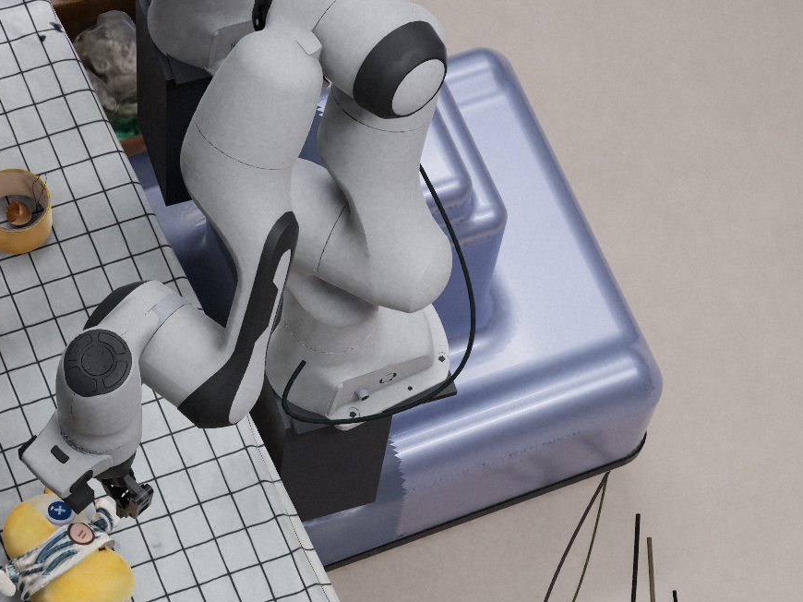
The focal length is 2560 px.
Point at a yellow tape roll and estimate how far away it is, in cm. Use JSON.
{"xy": [13, 177], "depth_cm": 310.4}
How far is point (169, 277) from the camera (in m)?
3.121
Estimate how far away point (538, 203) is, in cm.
362.0
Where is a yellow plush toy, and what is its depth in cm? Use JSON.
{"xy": [47, 555], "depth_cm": 286.2}
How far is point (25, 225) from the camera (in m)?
3.128
